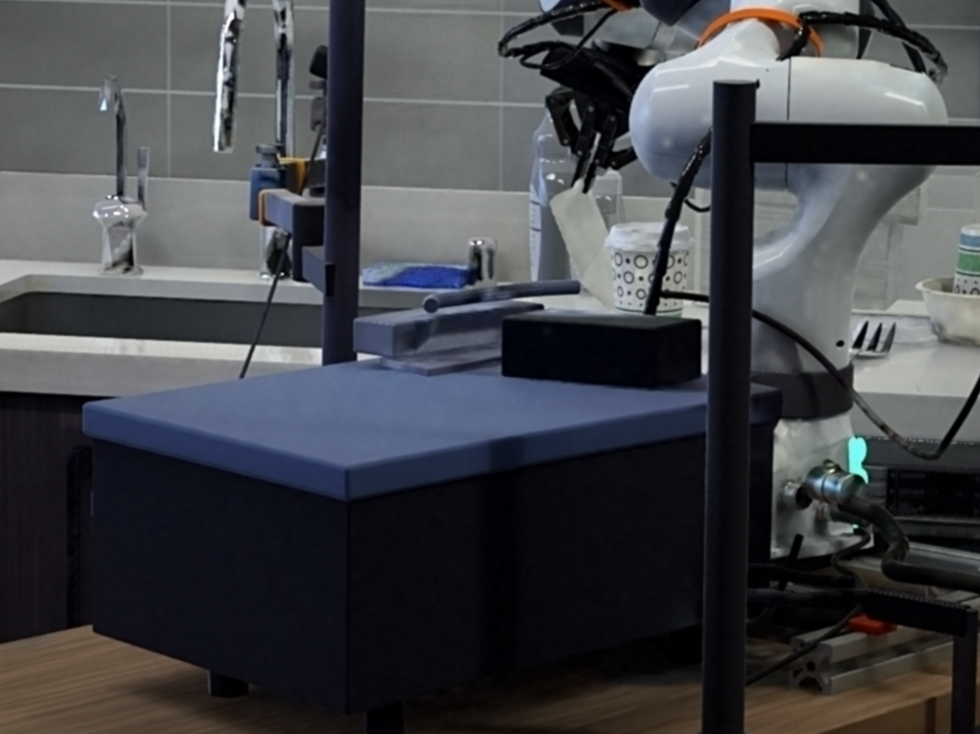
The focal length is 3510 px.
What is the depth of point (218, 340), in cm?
398.7
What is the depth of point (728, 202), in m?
2.337
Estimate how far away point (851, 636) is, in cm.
256.0
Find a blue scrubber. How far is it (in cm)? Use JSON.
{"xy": [448, 274], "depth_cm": 395.0}
